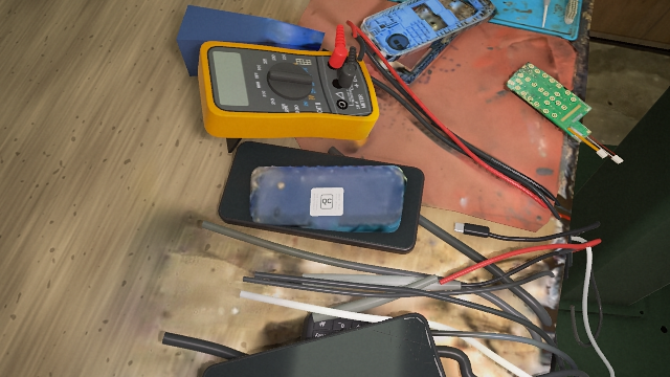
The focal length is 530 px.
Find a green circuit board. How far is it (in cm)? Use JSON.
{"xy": [540, 87], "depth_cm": 49.1}
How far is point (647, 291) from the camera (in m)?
0.862
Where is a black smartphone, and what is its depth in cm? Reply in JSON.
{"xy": [266, 154], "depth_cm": 46.3}
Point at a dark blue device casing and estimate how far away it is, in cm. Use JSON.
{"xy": [298, 194], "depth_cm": 43.8}
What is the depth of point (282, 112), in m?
0.422
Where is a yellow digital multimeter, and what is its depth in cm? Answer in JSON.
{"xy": [300, 87], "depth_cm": 43.7}
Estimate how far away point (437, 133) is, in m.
0.476
